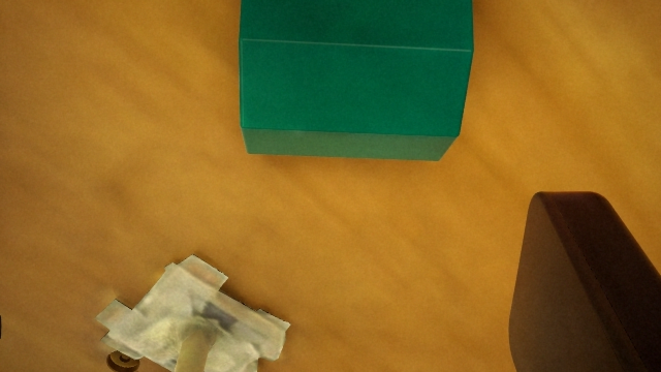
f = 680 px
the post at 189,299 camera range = 17.6cm
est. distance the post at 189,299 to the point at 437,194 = 6.9cm
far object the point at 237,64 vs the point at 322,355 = the point at 322,355
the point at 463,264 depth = 17.6cm
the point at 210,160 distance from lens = 15.9cm
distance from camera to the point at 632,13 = 14.3cm
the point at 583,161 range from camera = 16.1cm
